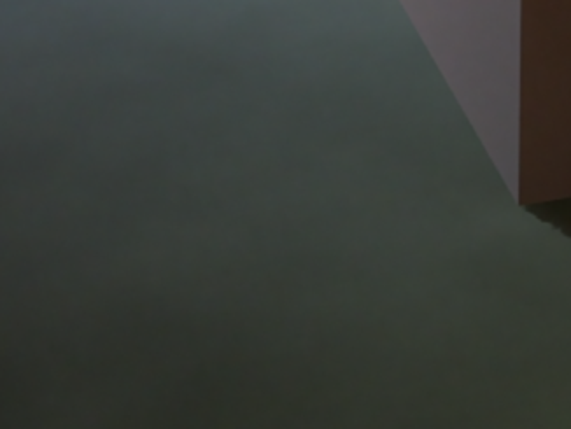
Q1. Okay, point (x=326, y=11) versus point (x=83, y=351): which one's closer to the camera?
A1. Point (x=83, y=351) is closer to the camera.

Q2. Depth estimate for point (x=37, y=233), please.
A2. Close to 1.68 m.

Q3. Would point (x=148, y=216) be more than 1 m from the camera in this shot? Answer yes or no.
A3. Yes

Q4. From the viewpoint of this shot, is point (x=503, y=218) under 0.8 m away? Answer yes or no.
A4. No

Q5. Estimate how far from the lens point (x=260, y=149) is.
A5. About 1.76 m from the camera.

Q6. distance point (x=260, y=149) and point (x=151, y=354)
A6. About 0.25 m.

